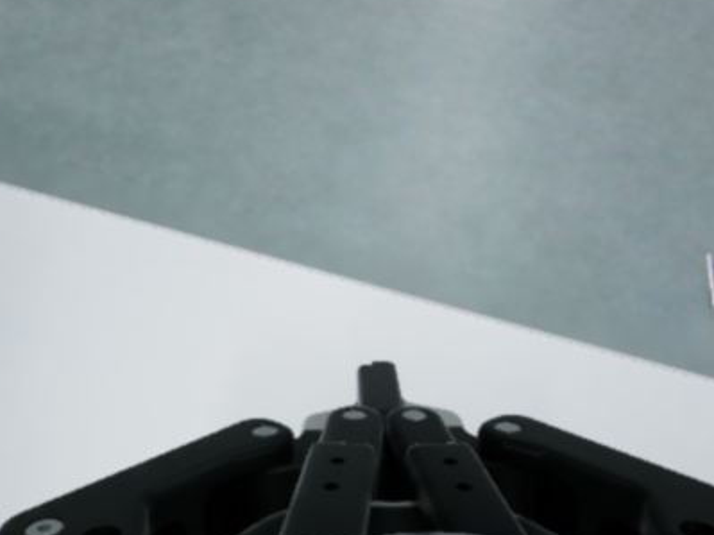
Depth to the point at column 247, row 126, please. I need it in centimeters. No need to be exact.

140

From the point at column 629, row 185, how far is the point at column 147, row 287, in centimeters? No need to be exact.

120

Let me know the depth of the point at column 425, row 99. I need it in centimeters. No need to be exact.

147

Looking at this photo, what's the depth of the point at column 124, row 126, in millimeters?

1384

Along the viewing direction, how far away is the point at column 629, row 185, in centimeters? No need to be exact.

139

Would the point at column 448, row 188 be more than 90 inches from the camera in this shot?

Nope.

